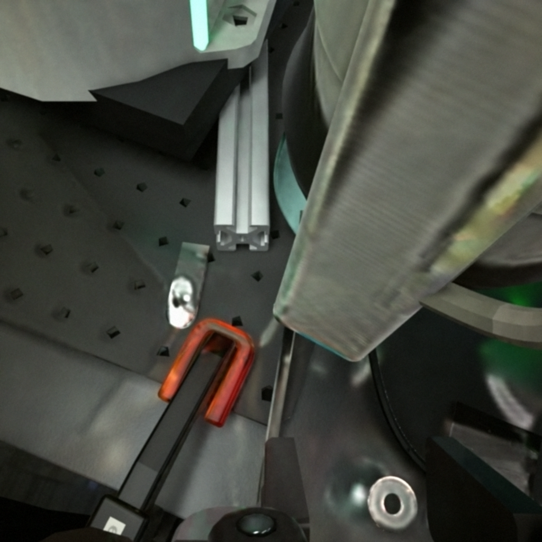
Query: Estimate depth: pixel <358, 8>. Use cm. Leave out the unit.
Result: 6
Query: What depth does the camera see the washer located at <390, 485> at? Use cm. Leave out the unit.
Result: 18
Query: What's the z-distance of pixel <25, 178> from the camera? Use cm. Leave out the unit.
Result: 23
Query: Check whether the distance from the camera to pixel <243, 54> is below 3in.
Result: no
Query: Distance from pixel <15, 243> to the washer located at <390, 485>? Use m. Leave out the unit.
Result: 0.21
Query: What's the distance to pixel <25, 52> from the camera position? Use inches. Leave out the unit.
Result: 7
